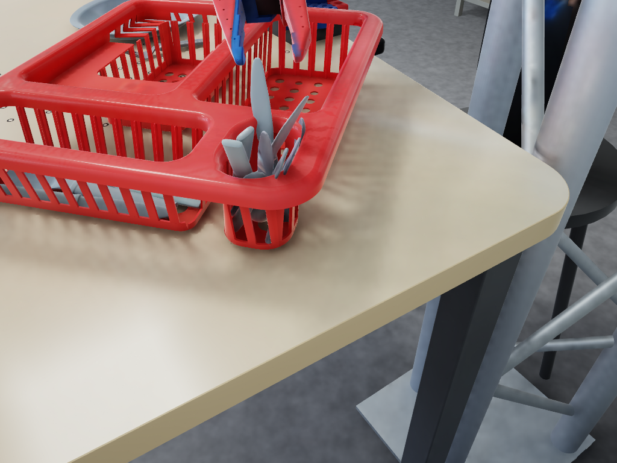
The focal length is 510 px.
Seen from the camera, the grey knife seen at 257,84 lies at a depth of 13.0 inches.
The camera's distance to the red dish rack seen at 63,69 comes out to 17.2 inches.
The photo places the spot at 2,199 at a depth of 14.8 inches.
